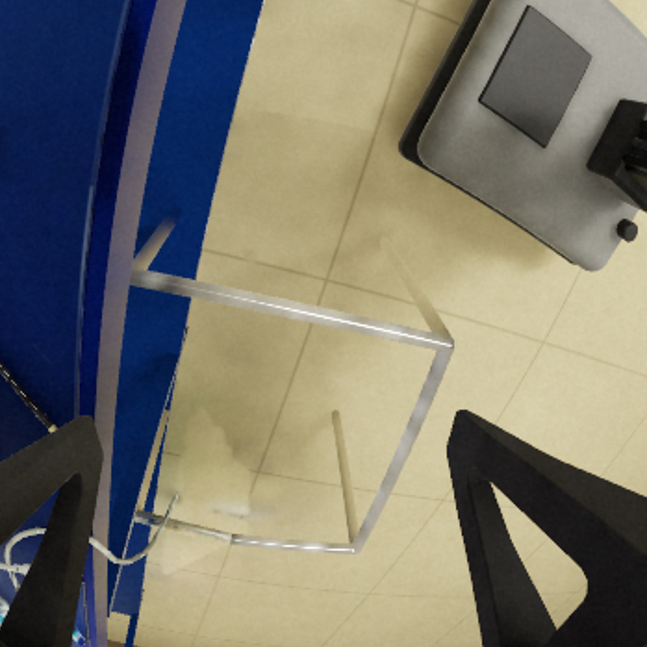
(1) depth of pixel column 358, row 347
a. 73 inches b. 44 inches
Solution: b.
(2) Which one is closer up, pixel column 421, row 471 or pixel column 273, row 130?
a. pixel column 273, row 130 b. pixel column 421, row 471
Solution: a.
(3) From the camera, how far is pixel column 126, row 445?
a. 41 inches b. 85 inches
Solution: a.
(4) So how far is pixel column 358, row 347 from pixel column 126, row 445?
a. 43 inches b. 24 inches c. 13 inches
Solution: b.
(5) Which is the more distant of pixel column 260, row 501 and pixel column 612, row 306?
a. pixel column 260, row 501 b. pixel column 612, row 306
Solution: a.
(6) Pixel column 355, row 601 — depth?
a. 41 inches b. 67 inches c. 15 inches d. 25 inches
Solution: b.
